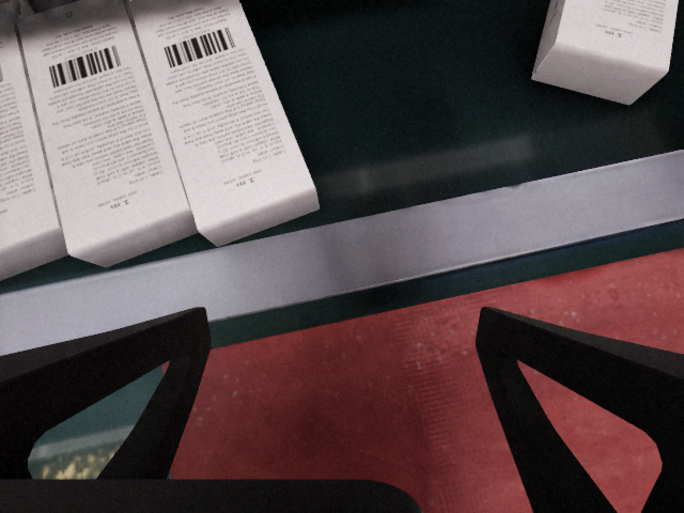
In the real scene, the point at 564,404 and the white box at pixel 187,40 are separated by 0.278 m, point to point.
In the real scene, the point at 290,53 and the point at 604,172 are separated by 0.206 m, point to point.
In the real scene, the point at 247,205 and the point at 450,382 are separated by 0.133 m, point to point.
